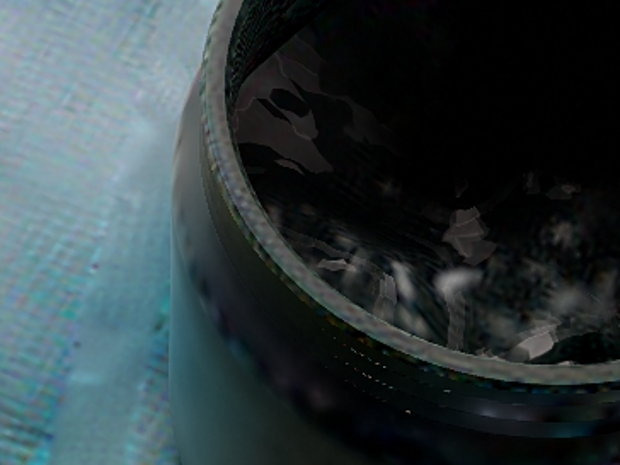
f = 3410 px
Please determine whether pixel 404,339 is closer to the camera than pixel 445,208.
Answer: Yes
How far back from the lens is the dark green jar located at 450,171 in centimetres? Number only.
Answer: 46.2
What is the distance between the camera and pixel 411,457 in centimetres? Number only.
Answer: 40.9
